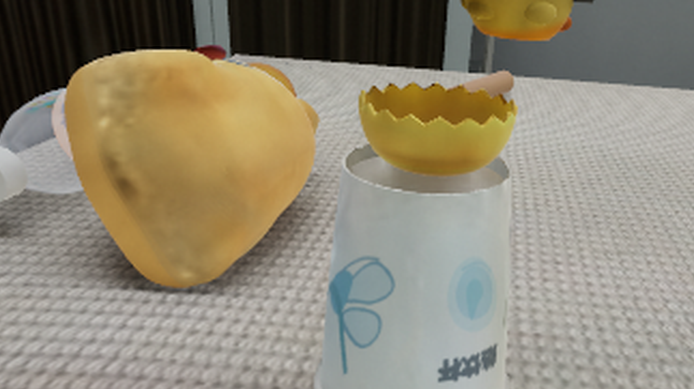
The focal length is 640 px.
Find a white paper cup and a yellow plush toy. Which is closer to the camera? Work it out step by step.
White paper cup: pixel (452, 295), depth ≈ 19.0 cm
Yellow plush toy: pixel (198, 153), depth ≈ 31.4 cm
Comparison: 19.0 < 31.4
Closer to the camera: white paper cup
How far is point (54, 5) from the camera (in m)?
0.731
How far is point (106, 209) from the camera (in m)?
0.318
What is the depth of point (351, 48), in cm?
137.0
